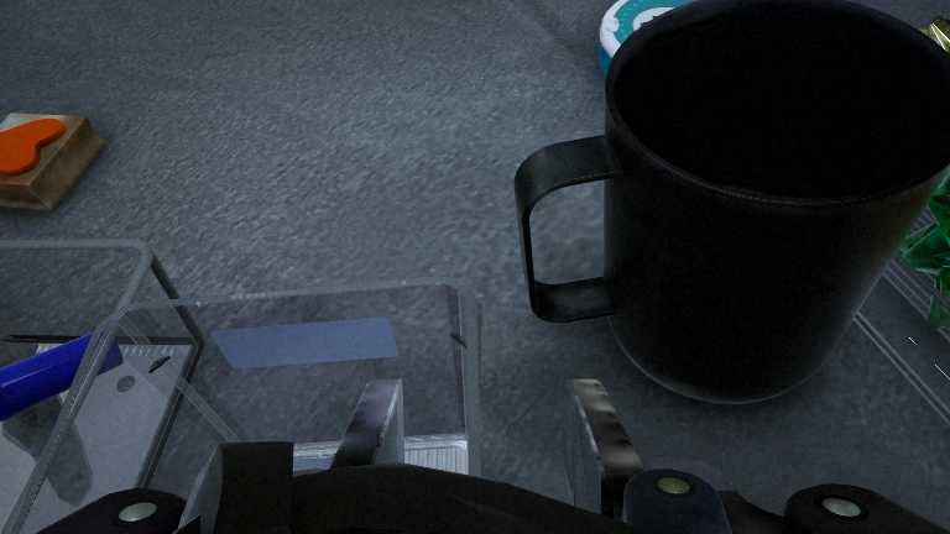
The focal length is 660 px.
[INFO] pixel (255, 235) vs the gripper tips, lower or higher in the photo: Higher.
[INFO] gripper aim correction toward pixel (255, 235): 100mm left; 12mm up.
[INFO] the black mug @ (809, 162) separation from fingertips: 149mm.
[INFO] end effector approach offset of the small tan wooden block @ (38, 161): 201mm.
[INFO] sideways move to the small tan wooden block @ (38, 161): 212mm left.
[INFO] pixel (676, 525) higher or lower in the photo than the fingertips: Lower.
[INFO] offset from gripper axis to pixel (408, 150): 34mm left; 49mm up.
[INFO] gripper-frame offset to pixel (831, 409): 115mm right; 32mm down; 80mm forward.
